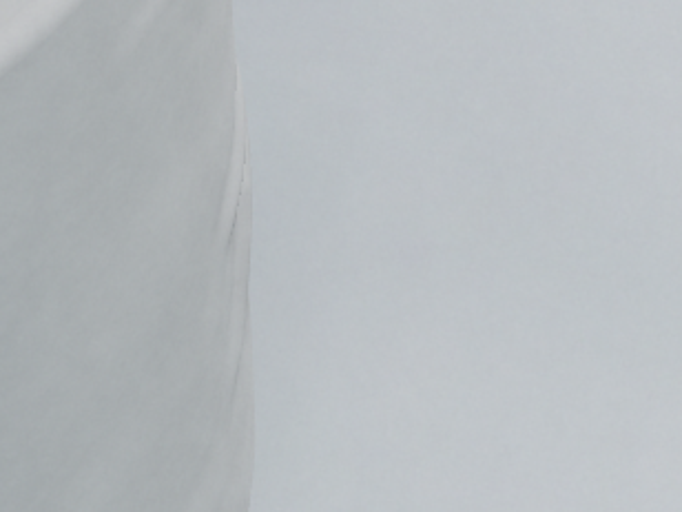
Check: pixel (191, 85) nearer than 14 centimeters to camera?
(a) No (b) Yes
(a) No
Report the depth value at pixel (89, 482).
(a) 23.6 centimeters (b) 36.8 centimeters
(a) 23.6 centimeters
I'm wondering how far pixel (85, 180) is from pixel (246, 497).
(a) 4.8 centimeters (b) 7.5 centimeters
(b) 7.5 centimeters
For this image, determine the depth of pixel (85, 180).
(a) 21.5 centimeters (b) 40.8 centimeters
(a) 21.5 centimeters
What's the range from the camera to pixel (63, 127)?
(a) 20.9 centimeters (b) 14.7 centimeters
(a) 20.9 centimeters
